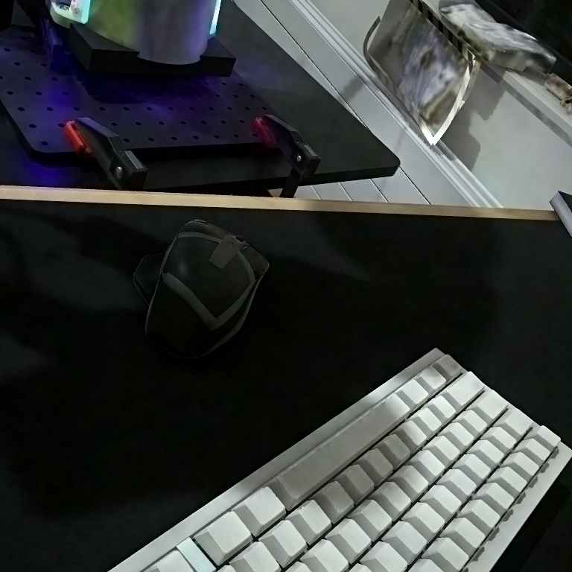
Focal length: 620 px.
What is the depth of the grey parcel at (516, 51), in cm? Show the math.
Actual size ~ 19.5 cm
Edges: (461, 27), (551, 67)
Apparent size = sqrt((551 - 461)**2 + (67 - 27)**2) = 98 px
Distance = focal length * actual size / apparent size = 620 * 19.5 / 98 = 123.4 cm
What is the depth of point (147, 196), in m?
0.495
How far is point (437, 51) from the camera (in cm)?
117.1
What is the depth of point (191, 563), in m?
0.275
